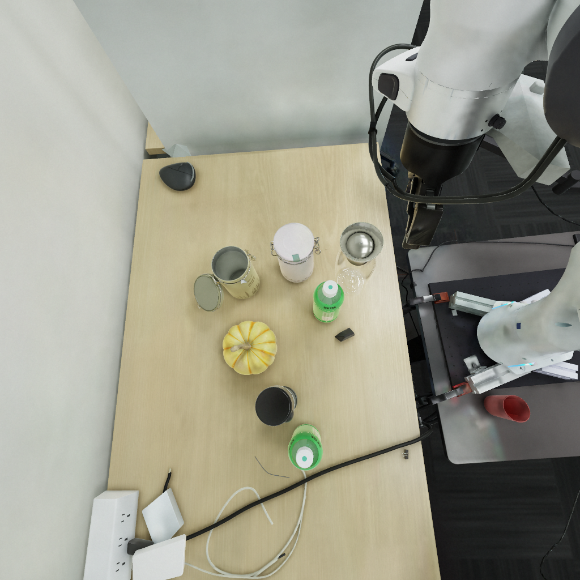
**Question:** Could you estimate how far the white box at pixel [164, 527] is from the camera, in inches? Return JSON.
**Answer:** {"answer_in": 27.7}

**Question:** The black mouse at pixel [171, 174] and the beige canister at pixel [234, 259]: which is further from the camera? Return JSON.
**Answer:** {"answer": "black mouse"}

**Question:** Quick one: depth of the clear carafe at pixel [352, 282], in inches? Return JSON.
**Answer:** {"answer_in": 28.4}

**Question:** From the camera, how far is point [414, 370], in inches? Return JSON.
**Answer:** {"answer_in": 60.9}

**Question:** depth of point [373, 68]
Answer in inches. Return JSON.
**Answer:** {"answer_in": 15.0}

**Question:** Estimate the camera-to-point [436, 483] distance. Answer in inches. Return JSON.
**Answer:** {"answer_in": 55.5}

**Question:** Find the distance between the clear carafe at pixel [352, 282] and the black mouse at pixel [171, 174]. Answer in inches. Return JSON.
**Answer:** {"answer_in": 24.6}

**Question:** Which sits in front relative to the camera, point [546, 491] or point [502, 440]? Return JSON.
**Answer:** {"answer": "point [502, 440]"}

